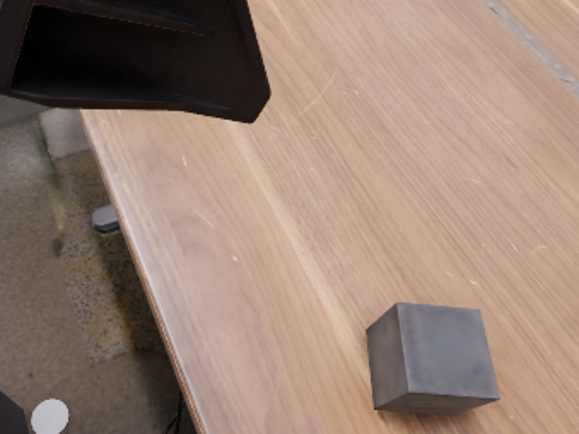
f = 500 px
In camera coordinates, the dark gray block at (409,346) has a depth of 298 millimeters.
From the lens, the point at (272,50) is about 480 millimeters away.
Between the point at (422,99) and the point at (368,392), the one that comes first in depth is the point at (368,392).
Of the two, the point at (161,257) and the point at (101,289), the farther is the point at (101,289).
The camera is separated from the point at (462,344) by 306 millimeters.
